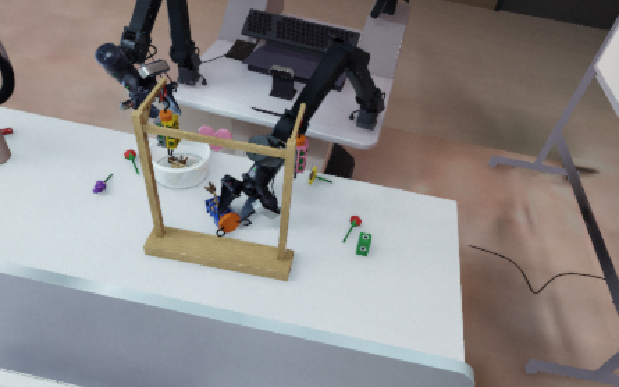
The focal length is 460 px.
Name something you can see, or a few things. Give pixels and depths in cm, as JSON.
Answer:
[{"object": "wooden stand", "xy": [166, 240], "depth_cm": 106.0}, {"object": "hanging cage", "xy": [164, 119], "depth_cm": 96.2}]

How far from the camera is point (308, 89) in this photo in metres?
1.08

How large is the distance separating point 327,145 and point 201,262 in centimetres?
77.9

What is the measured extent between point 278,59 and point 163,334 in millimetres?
1264

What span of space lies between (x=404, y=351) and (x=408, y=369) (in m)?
0.03

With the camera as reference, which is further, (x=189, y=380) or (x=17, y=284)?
(x=189, y=380)

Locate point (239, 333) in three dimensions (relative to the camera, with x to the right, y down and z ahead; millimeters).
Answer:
(-89, 180, 598)

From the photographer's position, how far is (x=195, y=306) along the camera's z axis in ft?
1.95

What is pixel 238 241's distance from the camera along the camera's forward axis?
42.42 inches

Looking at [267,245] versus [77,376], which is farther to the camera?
[267,245]

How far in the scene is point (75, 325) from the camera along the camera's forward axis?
0.67 meters

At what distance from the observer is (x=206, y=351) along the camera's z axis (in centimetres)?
64.9

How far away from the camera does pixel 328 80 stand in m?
1.09

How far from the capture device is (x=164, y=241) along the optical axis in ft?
3.47

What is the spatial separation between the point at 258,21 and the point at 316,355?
1480 millimetres

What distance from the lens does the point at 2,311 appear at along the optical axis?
26.77 inches

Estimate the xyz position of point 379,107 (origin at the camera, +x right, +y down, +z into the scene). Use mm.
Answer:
(211, -260, 1402)

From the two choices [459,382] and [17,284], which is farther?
[17,284]
